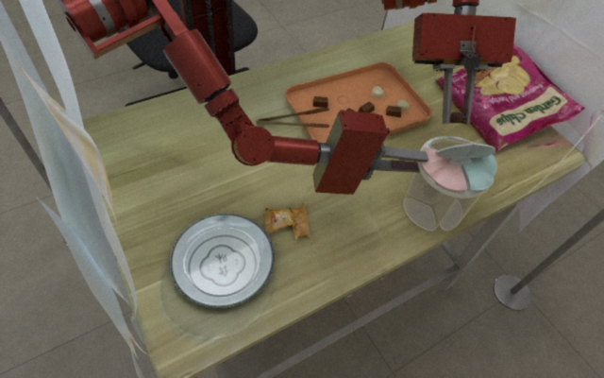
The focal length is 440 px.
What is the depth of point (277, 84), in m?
1.079
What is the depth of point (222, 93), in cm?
62.5
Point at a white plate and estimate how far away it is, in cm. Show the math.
Location: (219, 265)
Edges: (169, 260), (274, 260)
Span in the image = 274 − 169 = 105 px
Physical span ≈ 18.5 cm
Distance = focal length × physical span ÷ span in the image = 440 × 18.5 ÷ 105 = 77.5 cm
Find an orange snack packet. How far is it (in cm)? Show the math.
Location: (274, 221)
Edges: (265, 221), (293, 221)
Span in the image = 293 − 265 = 28 px
Physical span ≈ 5.4 cm
Distance = focal length × physical span ÷ span in the image = 440 × 5.4 ÷ 28 = 84.9 cm
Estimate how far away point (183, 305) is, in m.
0.735
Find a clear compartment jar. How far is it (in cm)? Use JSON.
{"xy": [444, 187], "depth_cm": 74.0}
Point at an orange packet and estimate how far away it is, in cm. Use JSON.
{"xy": [301, 219], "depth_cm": 84.0}
